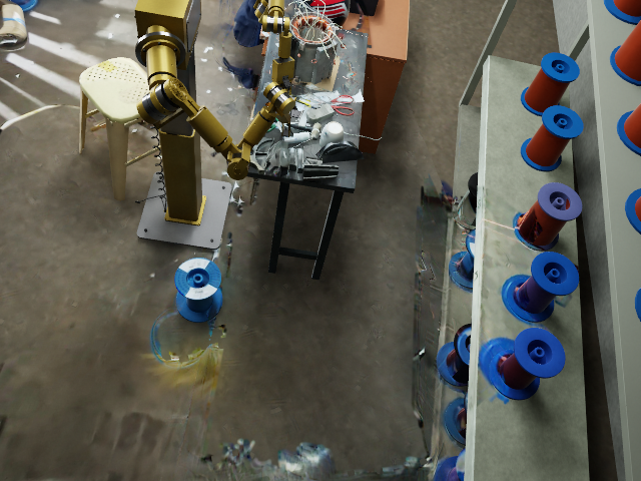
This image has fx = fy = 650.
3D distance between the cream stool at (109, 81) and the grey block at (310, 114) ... 4 feet
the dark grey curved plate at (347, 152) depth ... 9 feet
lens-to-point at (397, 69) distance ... 11 feet
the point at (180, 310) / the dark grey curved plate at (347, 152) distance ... 4 feet
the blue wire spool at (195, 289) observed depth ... 10 feet
